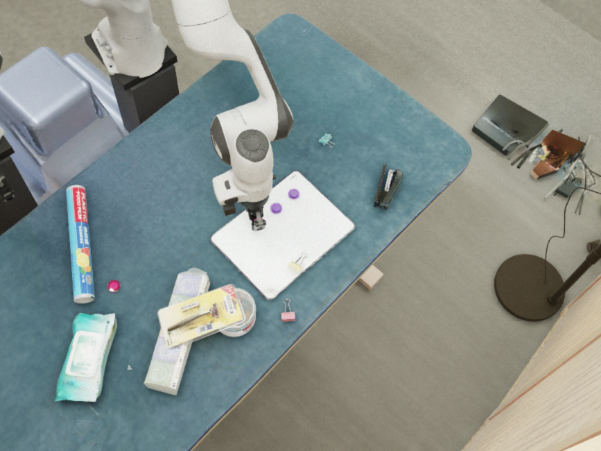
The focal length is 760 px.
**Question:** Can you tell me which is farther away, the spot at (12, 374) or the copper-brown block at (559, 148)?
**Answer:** copper-brown block at (559, 148)

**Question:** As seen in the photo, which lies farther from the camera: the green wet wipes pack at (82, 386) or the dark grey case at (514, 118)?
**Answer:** dark grey case

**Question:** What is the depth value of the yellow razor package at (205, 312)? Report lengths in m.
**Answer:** 1.71

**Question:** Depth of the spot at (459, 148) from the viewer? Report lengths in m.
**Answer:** 2.04

